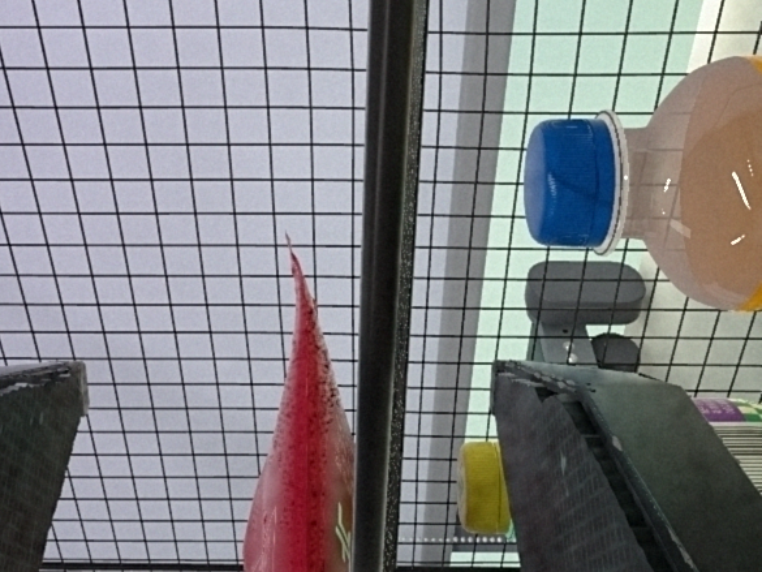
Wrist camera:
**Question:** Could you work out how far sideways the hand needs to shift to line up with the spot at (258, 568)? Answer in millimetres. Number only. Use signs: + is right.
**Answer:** -15

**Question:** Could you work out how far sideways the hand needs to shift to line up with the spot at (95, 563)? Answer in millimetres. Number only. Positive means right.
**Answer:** -99

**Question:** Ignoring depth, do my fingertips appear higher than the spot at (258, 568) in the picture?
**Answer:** yes

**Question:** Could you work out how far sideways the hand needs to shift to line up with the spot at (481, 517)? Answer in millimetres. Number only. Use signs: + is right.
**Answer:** +49

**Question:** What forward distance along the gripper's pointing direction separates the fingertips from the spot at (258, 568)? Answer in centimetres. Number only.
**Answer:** 10.1

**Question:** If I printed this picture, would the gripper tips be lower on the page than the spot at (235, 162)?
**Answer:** yes

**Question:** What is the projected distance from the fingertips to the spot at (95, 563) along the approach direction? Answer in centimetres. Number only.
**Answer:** 23.8

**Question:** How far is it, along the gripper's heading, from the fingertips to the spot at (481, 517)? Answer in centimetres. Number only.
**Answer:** 16.5

